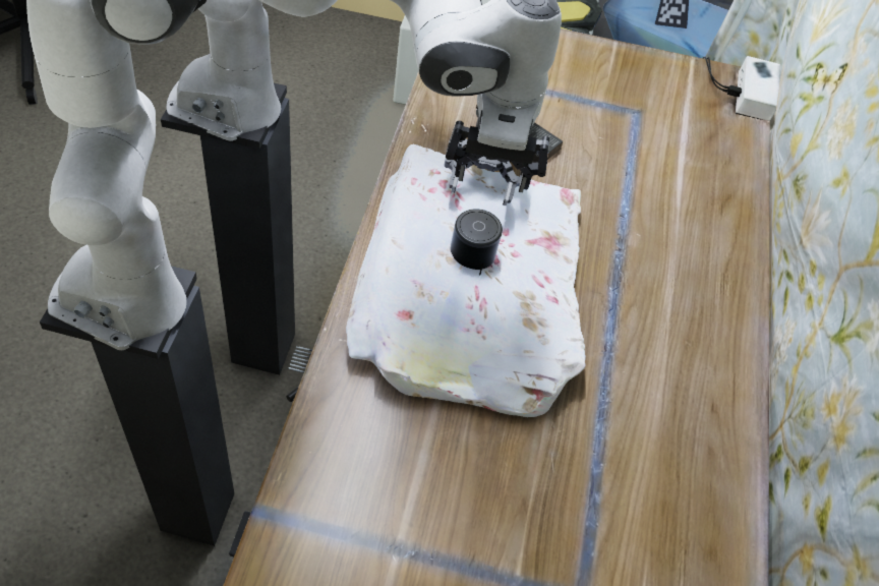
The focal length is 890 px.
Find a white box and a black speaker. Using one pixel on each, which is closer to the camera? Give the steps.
White box: pixel (758, 80), depth ≈ 183.9 cm
Black speaker: pixel (474, 246), depth ≈ 145.3 cm
Comparison: 145.3 < 183.9
Closer: black speaker
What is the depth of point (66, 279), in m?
1.409
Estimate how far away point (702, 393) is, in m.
1.440
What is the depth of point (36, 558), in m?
2.103
